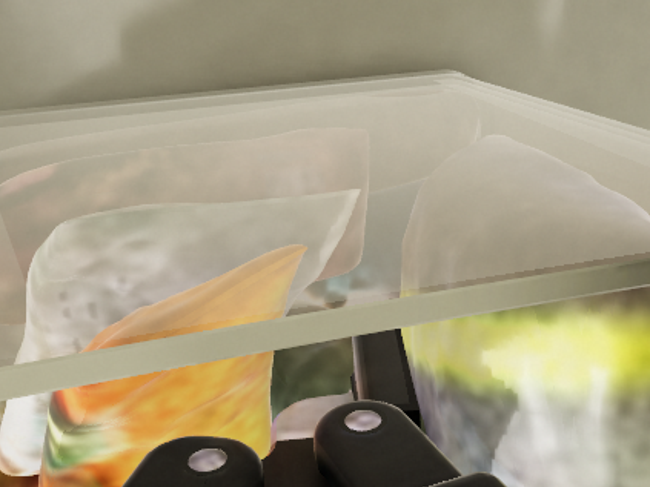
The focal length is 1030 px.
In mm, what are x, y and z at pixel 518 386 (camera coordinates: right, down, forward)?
(32, 24, 169)

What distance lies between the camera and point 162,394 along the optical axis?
16.0 centimetres

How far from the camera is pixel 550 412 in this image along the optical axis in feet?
0.549

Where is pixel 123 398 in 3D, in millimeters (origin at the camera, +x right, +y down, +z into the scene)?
(-30, 23, 153)

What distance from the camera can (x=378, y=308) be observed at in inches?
4.08

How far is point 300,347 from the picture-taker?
0.666 feet

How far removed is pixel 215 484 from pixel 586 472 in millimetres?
79

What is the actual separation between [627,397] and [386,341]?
4.2 cm

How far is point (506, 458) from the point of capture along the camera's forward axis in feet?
0.568

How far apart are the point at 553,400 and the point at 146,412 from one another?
0.066 meters

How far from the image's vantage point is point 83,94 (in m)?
0.236

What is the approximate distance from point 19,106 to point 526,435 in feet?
0.442

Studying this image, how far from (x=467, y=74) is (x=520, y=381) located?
0.115 m

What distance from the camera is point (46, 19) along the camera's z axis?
9.02 inches

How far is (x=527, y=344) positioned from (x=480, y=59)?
0.378ft

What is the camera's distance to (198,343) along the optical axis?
9.9 centimetres

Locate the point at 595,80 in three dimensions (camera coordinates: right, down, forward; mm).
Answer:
(72, -43, 274)

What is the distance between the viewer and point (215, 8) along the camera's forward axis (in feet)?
0.784
